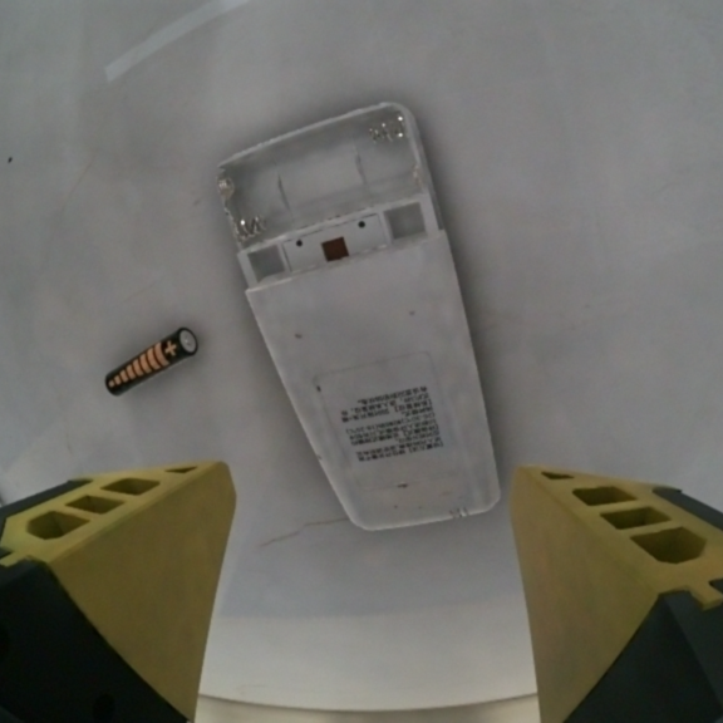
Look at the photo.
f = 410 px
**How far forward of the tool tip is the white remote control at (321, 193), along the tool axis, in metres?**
0.027 metres

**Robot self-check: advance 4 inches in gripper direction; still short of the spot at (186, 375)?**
no

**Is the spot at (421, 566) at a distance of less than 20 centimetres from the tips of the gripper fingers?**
yes

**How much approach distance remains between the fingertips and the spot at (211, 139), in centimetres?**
3.3 centimetres

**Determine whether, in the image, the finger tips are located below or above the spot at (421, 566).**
above

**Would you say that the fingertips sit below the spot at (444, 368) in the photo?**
yes

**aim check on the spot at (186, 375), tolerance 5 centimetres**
no

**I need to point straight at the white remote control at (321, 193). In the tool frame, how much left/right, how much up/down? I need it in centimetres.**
left by 1.2 centimetres, then up by 6.7 centimetres

